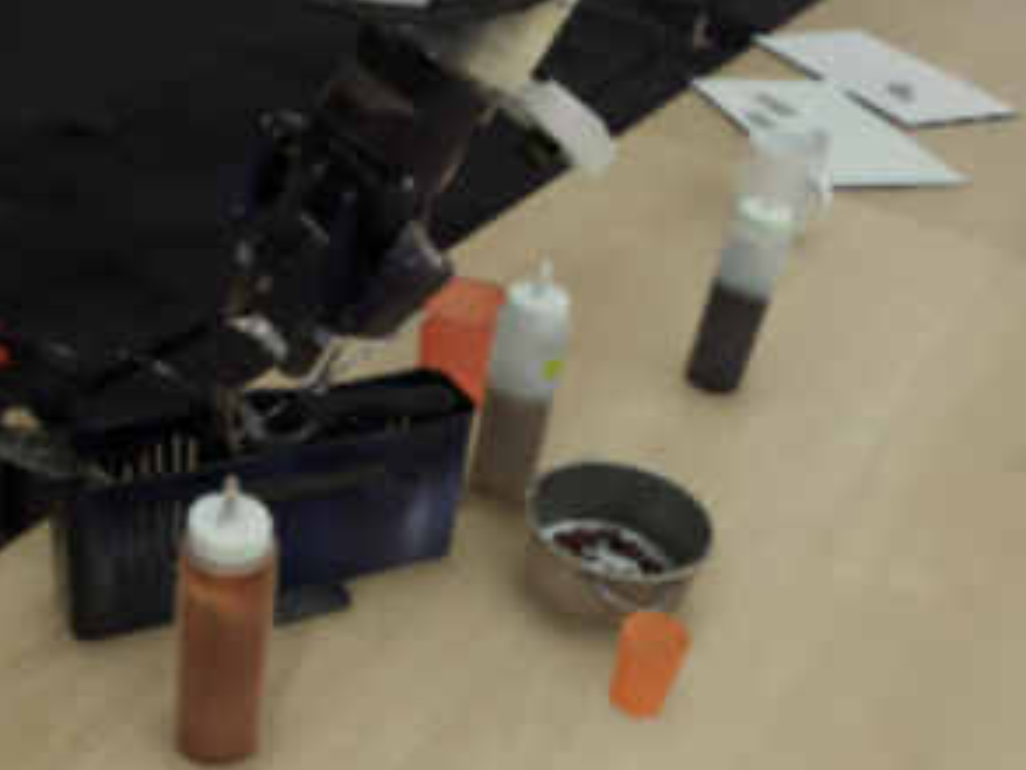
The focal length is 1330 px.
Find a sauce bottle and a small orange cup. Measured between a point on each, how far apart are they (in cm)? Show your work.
Sauce bottle: at (527, 348), depth: about 85.1 cm
Small orange cup: at (649, 631), depth: about 78.5 cm
Gap in the image plane: about 18.6 cm
Depth gap = 85.1 - 78.5 = 6.6 cm
Distance = sqrt(gap in the image plane^2 + depth gap^2) = sqrt(18.6^2 + 6.6^2) = 19.7 cm
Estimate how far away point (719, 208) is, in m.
1.374
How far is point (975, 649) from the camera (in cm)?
86.6
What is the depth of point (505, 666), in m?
0.801
